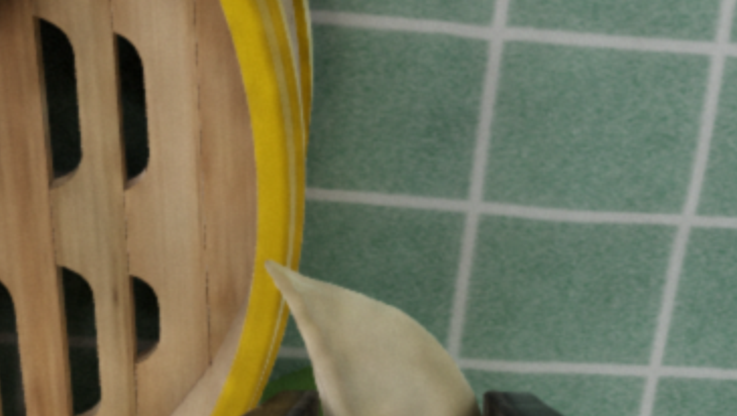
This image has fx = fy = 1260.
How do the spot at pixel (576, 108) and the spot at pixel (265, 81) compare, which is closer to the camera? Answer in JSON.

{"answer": "spot at pixel (265, 81)"}

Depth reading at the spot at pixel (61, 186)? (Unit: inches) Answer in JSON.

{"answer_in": 9.3}

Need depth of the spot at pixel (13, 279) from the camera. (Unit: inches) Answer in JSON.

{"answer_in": 9.6}

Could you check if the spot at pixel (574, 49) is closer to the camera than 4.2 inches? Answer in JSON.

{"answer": false}

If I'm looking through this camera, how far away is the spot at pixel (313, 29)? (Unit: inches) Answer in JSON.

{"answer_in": 10.0}

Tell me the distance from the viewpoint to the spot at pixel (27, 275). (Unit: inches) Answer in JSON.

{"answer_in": 9.6}

